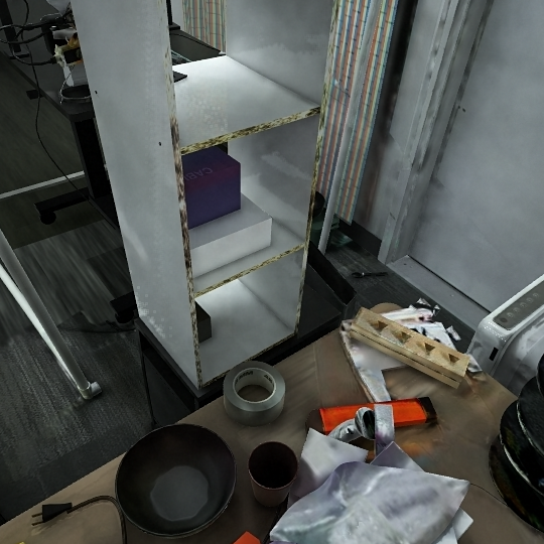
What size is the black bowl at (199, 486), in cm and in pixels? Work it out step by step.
True size ≈ 17.1 cm
Opposite edges: (132, 524), (220, 436)
Apparent size = sqrt((220 - 132)^2 + (524 - 436)^2) = 124 px
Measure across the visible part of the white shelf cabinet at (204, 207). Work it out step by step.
True size ≈ 71.0 cm
Opposite edges: (204, 59), (204, 386)
Apparent size = 386 - 59 = 327 px
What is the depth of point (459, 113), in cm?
180.8
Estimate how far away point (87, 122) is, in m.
2.089
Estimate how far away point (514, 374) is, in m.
1.414
